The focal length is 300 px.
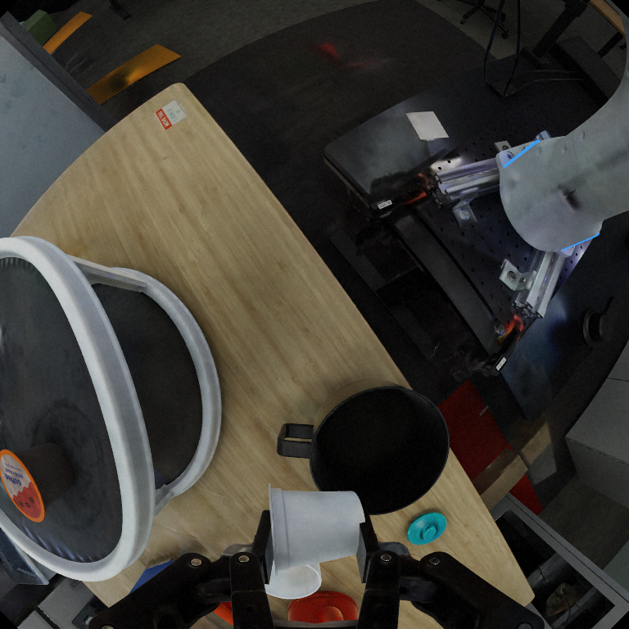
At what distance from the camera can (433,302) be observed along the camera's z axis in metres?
1.144

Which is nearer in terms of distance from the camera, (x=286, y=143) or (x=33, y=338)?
(x=33, y=338)

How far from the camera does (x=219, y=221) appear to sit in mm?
326

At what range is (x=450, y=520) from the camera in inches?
12.33

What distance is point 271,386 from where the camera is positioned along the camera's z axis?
0.319m

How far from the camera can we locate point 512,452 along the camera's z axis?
3.456 feet

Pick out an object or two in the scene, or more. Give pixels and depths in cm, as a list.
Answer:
- turquoise teapot lid (431,528): 29.1 cm
- black pot (370,450): 31.2 cm

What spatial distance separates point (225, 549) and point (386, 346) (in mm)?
1091

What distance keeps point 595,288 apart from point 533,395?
10.59 inches

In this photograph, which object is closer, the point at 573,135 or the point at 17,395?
the point at 17,395

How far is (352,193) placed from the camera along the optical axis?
1164mm

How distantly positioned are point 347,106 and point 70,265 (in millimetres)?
1452

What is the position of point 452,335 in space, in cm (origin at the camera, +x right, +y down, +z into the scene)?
(57.0, 8.6, 113.9)

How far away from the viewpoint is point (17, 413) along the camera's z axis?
0.139m

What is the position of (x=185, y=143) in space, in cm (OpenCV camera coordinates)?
(-17.4, -23.1, 33.1)

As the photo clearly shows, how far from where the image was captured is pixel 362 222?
1158 mm

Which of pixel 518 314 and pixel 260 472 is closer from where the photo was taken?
pixel 260 472

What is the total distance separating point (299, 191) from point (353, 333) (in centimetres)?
100.2
